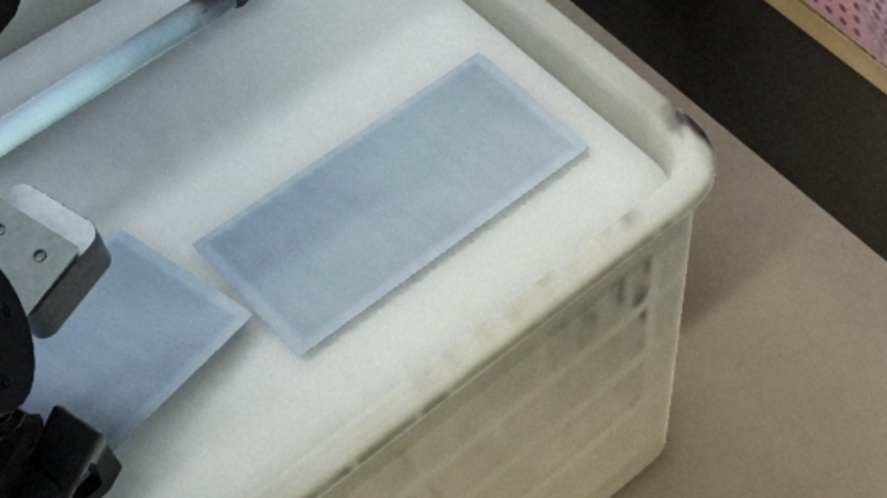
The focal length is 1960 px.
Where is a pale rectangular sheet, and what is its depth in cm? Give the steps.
Position in the image: (376, 226)
Edge pixels: (245, 301), (530, 95)
Size in the image = √((530 − 245)² + (301 − 95)²) = 352 px
Real size ≈ 16.5 cm
Distance = focal length × real size / size in the image = 1960 × 16.5 / 352 = 91.9 cm
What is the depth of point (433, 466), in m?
0.838
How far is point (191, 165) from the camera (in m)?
0.897
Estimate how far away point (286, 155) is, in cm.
90.0
